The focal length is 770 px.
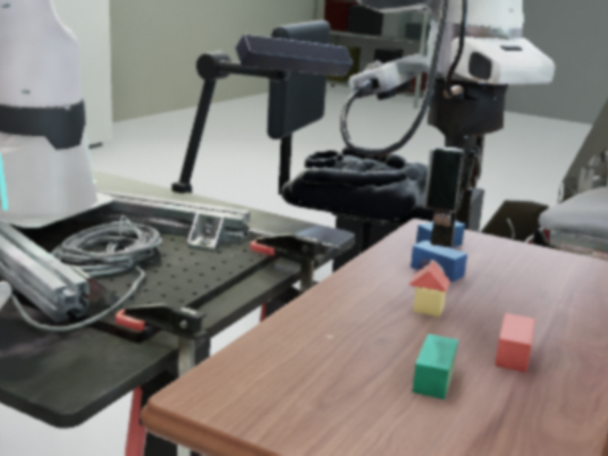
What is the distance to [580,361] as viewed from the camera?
73.0 cm

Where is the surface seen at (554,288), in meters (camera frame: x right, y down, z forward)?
(0.295, 0.072, 0.896)

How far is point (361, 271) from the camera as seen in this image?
91.2 cm

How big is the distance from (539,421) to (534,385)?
0.060m

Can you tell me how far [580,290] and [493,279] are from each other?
0.101 metres

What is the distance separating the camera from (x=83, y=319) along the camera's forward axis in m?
0.836

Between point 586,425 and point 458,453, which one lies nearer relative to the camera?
point 458,453

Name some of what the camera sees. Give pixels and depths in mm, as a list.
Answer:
- coiled grey cable [65,250]: 969 mm
- green block [433,366]: 645 mm
- red triangle roof block [431,281]: 794 mm

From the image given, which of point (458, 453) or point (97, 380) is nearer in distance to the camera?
point (458, 453)

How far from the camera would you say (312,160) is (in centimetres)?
216.8

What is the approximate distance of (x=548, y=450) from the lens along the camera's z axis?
591mm

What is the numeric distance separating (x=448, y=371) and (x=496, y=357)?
0.285 ft

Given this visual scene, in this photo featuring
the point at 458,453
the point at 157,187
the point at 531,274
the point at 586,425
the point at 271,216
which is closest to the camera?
the point at 458,453

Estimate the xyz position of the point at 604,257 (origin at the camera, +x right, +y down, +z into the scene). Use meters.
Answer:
(0.655, 0.064, 1.666)

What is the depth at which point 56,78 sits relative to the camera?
0.953 m

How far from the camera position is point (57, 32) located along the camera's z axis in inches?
36.87

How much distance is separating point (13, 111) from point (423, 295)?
0.548 m

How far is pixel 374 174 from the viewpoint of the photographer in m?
2.054
